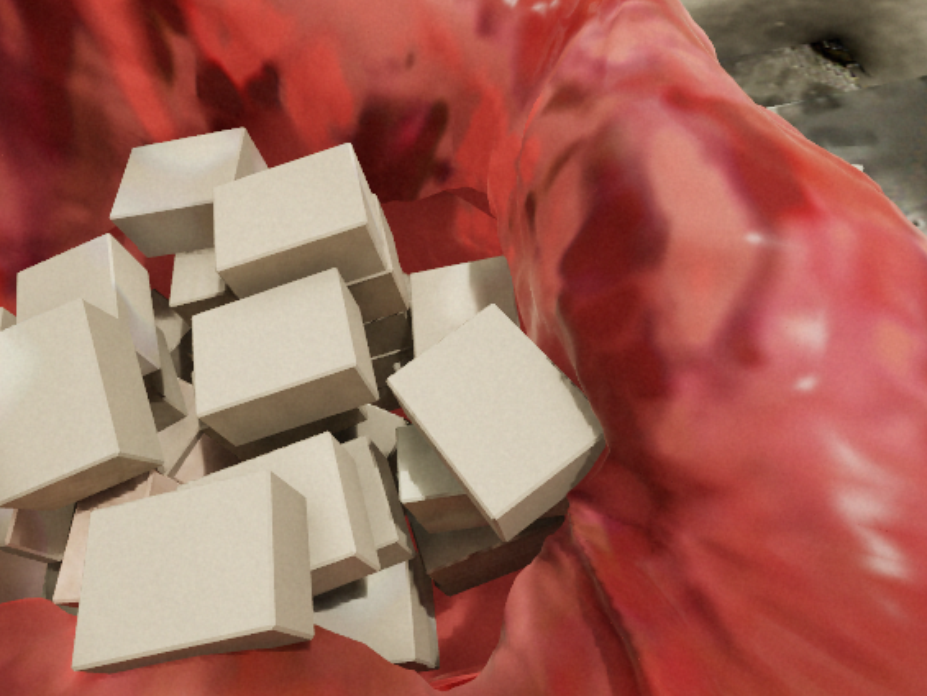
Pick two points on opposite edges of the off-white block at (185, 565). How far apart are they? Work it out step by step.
Physical span: about 2.8 cm
Opposite edges: (173, 491), (200, 654)
Apparent span = sqrt((200 - 173)^2 + (654 - 491)^2) = 165 px
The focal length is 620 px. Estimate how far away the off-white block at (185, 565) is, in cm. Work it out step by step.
Distance = focal length * physical span / apparent span = 620 * 2.8 / 165 = 10.5 cm
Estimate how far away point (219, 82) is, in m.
0.166
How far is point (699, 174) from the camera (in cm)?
9.1
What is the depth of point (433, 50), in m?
0.139
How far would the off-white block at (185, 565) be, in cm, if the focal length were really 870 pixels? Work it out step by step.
Distance = focal length * physical span / apparent span = 870 * 2.8 / 165 = 14.8 cm
